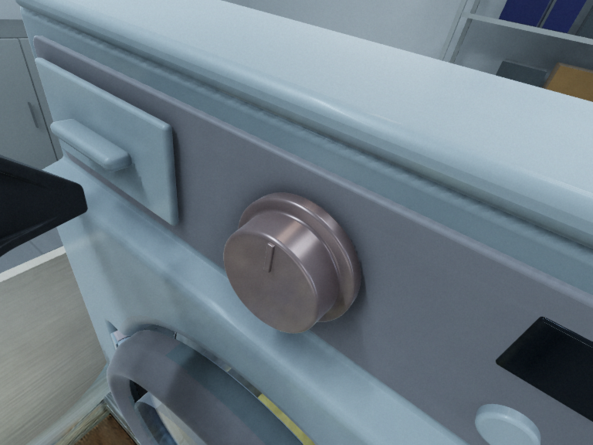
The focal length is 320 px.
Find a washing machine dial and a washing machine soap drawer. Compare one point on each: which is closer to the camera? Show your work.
Washing machine dial: at (320, 269), depth: about 9.2 cm
Washing machine soap drawer: at (81, 130), depth: about 15.3 cm
Depths: 9.2 < 15.3
Closer: washing machine dial
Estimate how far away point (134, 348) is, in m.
0.195
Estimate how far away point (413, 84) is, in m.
0.118
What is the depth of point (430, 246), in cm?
8.4
